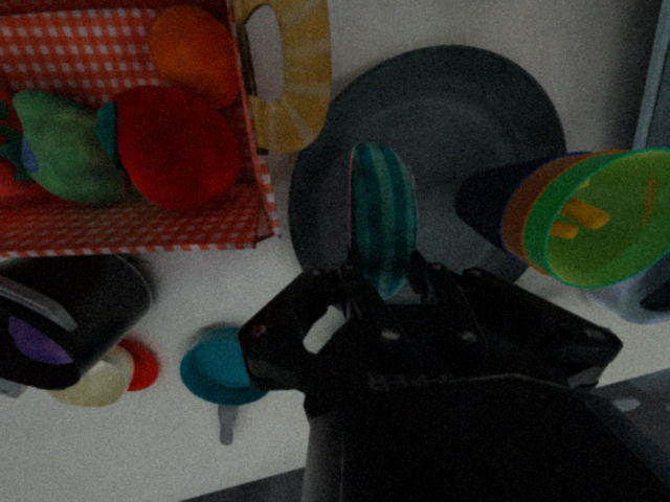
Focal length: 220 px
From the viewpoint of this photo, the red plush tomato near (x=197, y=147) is 13.1 centimeters away.
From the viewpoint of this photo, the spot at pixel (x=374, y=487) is 3.3 centimeters away.
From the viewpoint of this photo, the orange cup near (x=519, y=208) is 13.5 centimeters away.
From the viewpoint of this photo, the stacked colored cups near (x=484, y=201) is 16.8 centimeters away.
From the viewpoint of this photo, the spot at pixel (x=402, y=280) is 15.8 centimeters away.
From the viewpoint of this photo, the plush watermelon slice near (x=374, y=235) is 13.9 centimeters away.
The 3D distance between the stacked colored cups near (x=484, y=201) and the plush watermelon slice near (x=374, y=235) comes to 9.9 centimeters.
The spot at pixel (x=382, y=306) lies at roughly 8.6 centimeters from the camera.
